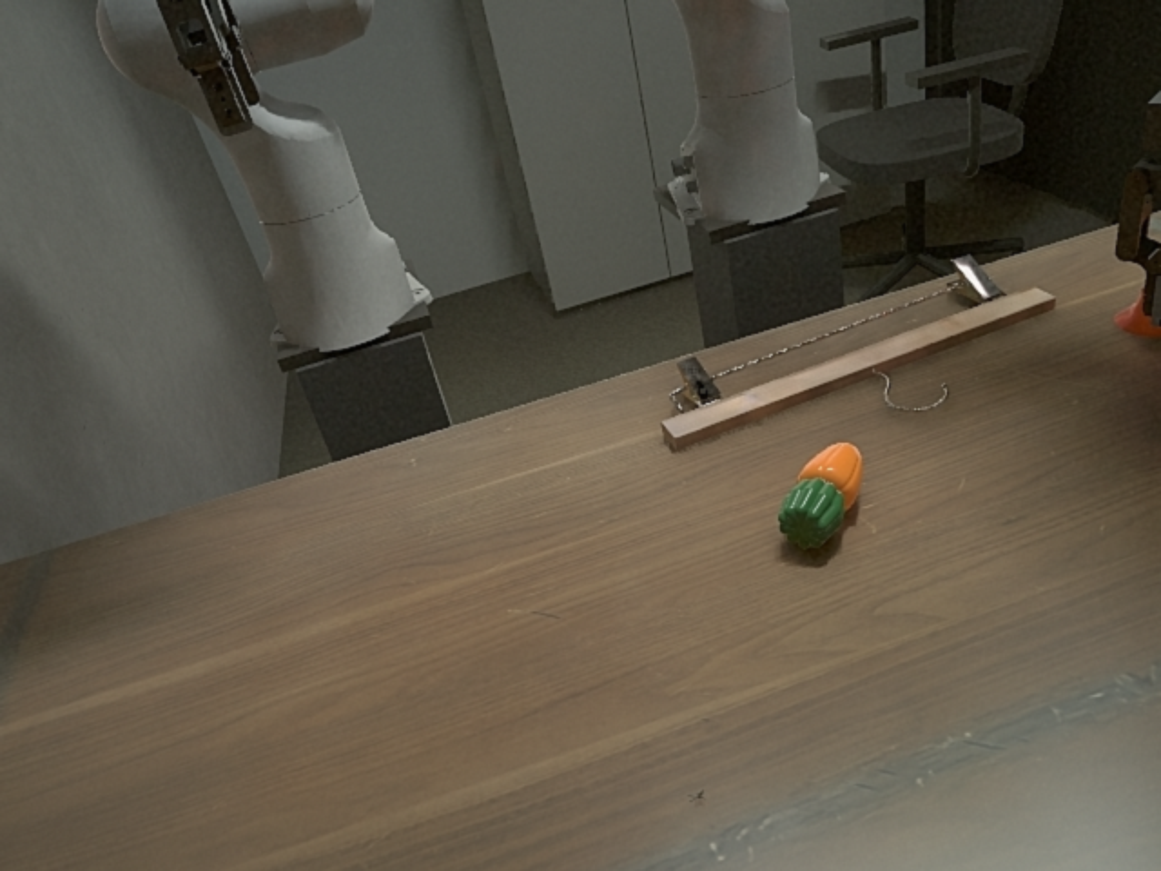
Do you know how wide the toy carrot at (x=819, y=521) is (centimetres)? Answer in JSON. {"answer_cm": 3.6}
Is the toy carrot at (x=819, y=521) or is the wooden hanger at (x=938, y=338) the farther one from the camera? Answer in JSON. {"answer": "wooden hanger"}
